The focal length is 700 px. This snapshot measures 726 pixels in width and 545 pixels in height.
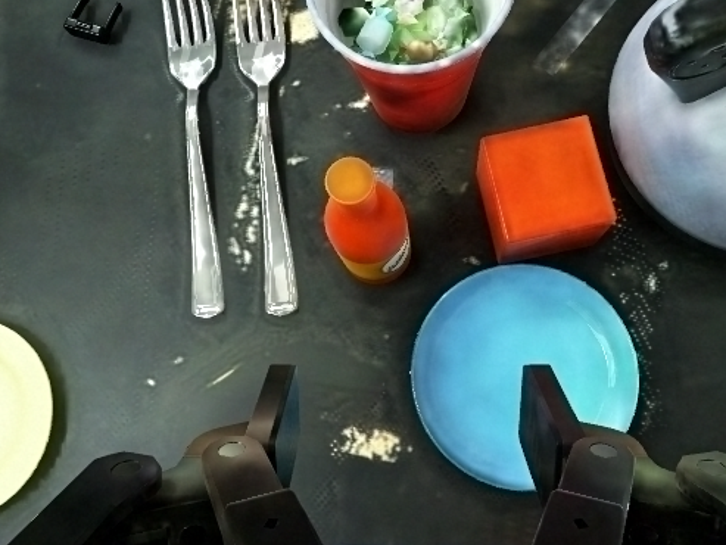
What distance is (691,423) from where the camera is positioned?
12.14 inches

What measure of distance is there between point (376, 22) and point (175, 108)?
0.133 meters

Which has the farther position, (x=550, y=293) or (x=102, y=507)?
(x=550, y=293)

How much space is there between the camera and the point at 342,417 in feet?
1.071

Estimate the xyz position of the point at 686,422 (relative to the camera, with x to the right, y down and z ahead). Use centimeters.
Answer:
(14.6, 6.7, 30.9)

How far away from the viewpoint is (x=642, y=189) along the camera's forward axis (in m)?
0.305

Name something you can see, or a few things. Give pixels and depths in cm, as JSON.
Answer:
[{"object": "fork", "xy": [190, 62], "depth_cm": 36.7}, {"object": "orange bottle", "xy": [388, 249], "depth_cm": 27.5}, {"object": "cube", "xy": [529, 212], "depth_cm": 28.7}]

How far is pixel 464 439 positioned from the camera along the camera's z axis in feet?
1.013

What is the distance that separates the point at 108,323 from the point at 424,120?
18.3 centimetres

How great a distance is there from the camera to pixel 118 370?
343 millimetres

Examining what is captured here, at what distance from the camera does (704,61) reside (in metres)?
0.232

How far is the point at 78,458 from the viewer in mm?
337

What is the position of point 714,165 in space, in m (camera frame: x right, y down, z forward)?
(0.138, -0.042, 0.269)

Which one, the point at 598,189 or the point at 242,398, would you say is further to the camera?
the point at 242,398

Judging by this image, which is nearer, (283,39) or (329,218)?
(329,218)

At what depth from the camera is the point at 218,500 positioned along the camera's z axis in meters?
0.120

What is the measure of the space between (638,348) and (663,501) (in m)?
0.204

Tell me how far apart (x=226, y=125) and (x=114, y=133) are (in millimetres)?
59
